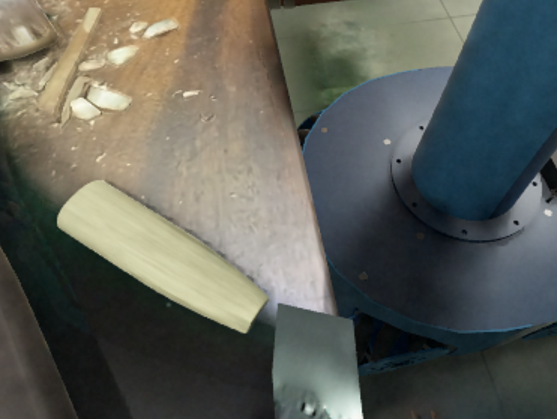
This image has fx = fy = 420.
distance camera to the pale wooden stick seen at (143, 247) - 17 centimeters
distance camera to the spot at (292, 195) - 18 centimeters
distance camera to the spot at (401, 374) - 80 centimeters
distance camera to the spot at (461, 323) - 57 centimeters
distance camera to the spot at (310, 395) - 11 centimeters
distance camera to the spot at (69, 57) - 23 centimeters
